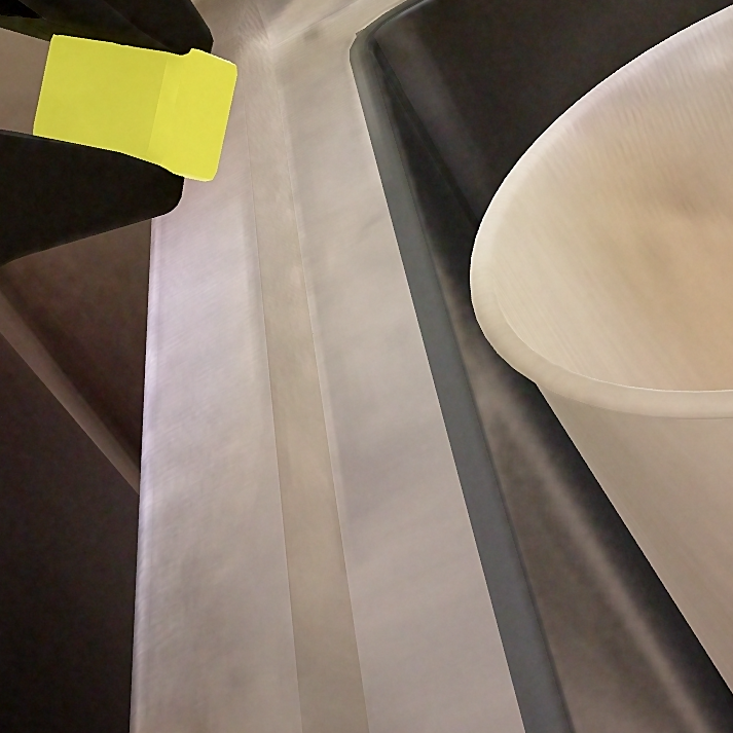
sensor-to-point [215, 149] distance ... 5 inches.
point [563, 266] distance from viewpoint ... 15 inches.
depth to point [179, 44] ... 5 inches.
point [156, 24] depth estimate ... 4 inches.
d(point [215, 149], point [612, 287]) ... 12 inches.
